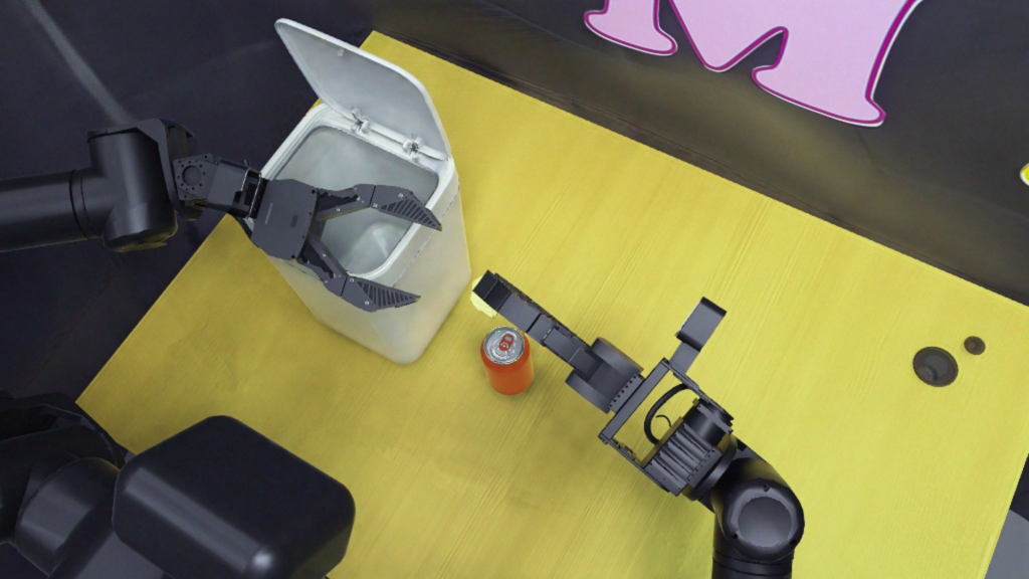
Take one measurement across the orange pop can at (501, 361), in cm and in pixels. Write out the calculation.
Physical size: about 6.4 cm
Edge pixels: (484, 366), (531, 354)
Size in the image = sqrt((531 - 484)^2 + (366 - 354)^2) = 49 px
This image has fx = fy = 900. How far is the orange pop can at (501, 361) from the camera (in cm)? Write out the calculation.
Depth = focal length * physical size / size in the image = 900 * 6.4 / 49 = 117.6 cm
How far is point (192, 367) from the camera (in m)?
1.33
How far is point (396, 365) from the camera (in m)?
1.31
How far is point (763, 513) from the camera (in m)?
0.82
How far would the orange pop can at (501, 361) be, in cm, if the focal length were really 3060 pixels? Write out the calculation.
Depth = focal length * physical size / size in the image = 3060 * 6.4 / 49 = 399.7 cm
